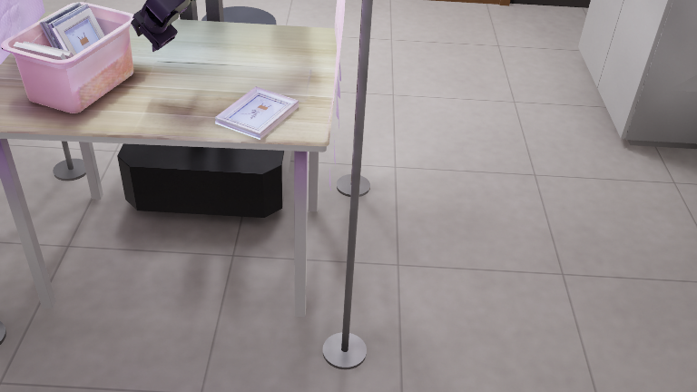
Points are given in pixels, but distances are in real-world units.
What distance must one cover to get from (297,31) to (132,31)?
0.538m

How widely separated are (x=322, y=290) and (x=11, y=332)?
1.011 m

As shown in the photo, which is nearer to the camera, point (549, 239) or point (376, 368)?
point (376, 368)

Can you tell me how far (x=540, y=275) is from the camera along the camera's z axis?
2.602 m

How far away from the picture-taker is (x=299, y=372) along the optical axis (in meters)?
2.219

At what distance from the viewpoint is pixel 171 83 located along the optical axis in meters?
2.099

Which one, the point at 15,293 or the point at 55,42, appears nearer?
the point at 55,42

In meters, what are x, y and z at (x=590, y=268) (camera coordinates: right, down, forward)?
(0.890, 0.266, 2.644)

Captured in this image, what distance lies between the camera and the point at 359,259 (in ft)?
8.613

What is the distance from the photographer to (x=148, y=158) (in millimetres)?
2632

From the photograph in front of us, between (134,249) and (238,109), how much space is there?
0.899 meters

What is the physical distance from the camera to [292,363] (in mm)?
2245

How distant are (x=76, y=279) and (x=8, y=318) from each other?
0.811ft

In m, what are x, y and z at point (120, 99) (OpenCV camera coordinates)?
(-0.641, -0.271, 2.017)

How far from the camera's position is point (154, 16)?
5.937 feet

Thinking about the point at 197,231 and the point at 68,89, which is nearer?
the point at 68,89

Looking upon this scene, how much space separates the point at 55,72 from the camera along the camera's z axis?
1862 mm

